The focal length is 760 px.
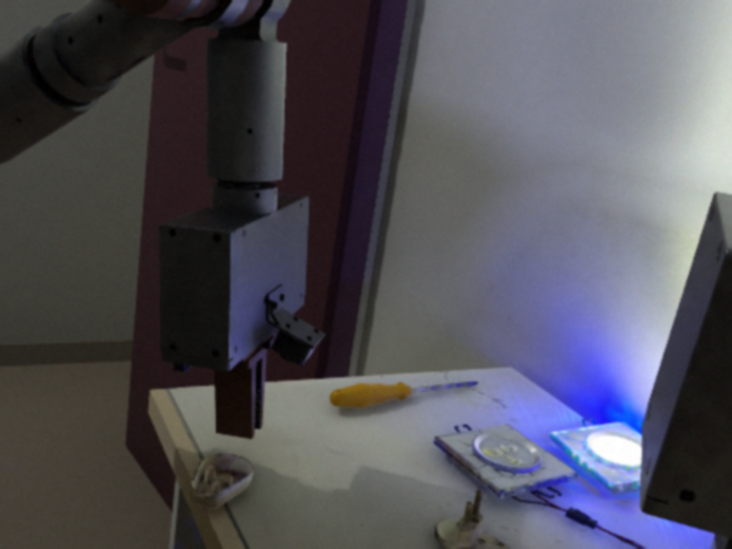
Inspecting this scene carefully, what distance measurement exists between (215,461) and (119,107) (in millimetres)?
1852

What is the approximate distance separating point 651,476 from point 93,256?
7.453 ft

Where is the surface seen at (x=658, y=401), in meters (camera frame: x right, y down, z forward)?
(0.087, 0.038, 0.226)

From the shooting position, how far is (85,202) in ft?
7.322

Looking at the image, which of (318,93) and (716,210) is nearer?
(716,210)

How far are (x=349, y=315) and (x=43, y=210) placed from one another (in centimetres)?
136.0

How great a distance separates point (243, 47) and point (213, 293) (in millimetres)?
144

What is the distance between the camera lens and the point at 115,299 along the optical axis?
2.363 m

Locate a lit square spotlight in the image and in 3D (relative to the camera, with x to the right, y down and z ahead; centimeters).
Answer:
(614, 469), at (20.3, 16.0, 62.3)

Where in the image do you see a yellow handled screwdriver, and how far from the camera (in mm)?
(378, 391), 693 mm

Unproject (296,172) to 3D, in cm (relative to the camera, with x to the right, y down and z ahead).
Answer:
(-11.1, -16.4, 122.3)

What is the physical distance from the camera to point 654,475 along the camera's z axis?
0.681ft

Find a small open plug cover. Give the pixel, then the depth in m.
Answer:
(218,488), 0.523 m

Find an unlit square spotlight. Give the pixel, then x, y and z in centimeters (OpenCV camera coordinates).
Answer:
(479,452), at (9.0, 14.1, 60.5)

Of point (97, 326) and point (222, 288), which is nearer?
point (222, 288)

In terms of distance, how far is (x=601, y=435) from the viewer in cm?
67.1

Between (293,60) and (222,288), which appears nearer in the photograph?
(222,288)

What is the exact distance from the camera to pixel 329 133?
3.747ft

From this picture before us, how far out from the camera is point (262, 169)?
0.466 meters

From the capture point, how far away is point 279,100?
1.526ft

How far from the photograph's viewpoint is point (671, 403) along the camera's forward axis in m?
0.203
